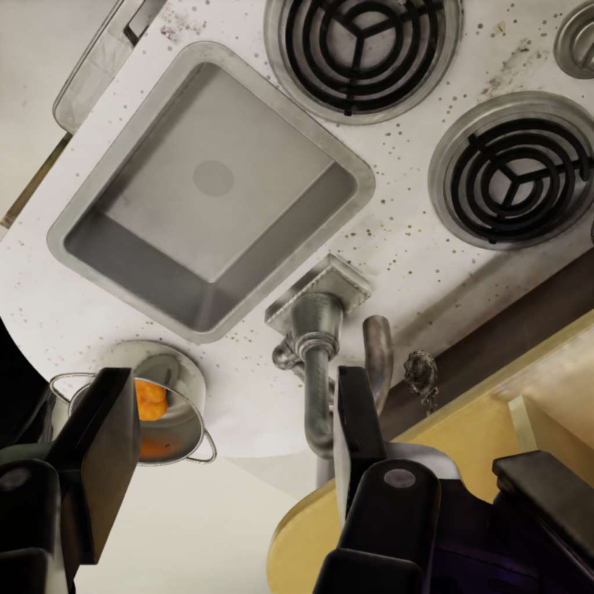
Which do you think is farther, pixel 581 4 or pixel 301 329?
pixel 301 329

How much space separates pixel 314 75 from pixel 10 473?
0.425 meters

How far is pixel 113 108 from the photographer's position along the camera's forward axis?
1.667 feet

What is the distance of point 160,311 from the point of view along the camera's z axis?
2.069 feet

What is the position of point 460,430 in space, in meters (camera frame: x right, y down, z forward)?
(0.086, 0.070, 0.350)

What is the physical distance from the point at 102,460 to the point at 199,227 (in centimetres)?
54.5

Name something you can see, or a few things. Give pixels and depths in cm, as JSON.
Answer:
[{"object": "tap spout", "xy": [320, 385], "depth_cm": 51.7}, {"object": "hanging utensil", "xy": [420, 385], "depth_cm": 56.3}]

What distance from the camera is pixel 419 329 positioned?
2.071 ft

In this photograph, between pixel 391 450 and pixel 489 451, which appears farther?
pixel 489 451

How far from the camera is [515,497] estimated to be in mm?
92

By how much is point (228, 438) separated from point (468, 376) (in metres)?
0.287

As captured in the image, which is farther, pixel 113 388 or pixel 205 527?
pixel 205 527

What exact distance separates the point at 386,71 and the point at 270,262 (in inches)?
8.05

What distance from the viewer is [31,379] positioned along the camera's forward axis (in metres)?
1.316

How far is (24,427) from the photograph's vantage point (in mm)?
1311

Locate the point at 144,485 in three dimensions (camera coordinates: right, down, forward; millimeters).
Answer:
(-405, 501, 1769)

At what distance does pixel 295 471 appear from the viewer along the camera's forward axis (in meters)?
1.697

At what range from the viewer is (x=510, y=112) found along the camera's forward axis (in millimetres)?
483
